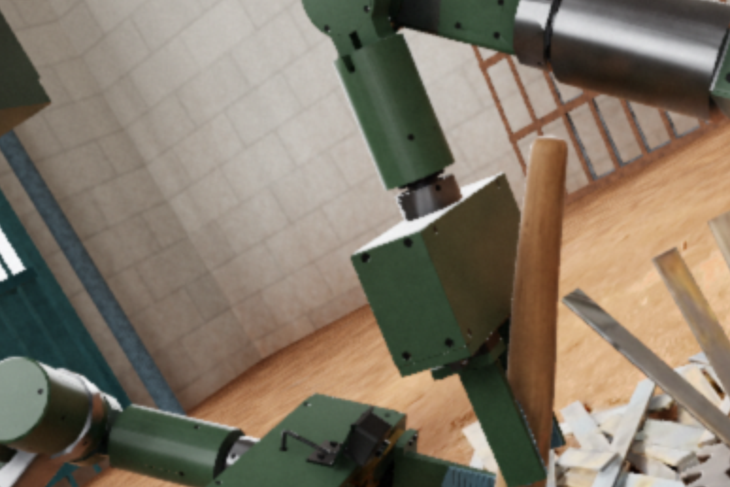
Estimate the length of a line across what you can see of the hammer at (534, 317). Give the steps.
Actual span ≈ 16.8 cm
Opposite edges: (528, 428), (544, 136)
Span in pixels = √((544 - 528)² + (428 - 136)²) = 292 px
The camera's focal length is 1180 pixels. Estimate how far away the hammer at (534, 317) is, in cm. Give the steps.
Distance from the camera = focal length × actual span / span in pixels = 1180 × 16.8 / 292 = 67.9 cm
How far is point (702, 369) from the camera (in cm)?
154.4
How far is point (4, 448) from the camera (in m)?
0.729
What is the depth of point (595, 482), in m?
1.298
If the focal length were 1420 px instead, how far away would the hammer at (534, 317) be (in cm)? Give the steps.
Distance from the camera = focal length × actual span / span in pixels = 1420 × 16.8 / 292 = 81.7 cm
